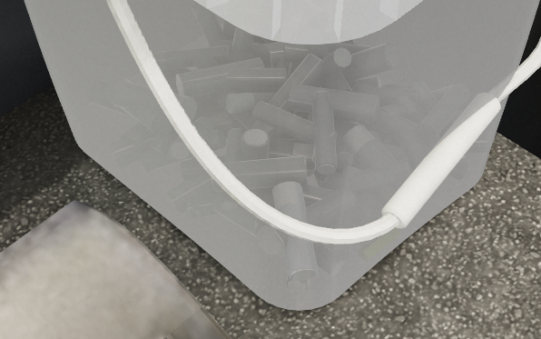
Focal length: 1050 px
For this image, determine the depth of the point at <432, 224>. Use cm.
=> 54
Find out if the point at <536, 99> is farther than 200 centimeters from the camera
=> no
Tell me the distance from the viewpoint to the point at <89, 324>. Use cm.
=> 36
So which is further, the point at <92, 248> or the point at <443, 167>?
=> point at <443, 167>
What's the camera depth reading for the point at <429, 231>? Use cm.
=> 53
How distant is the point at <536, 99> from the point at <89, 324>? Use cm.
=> 90
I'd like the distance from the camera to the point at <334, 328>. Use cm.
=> 50
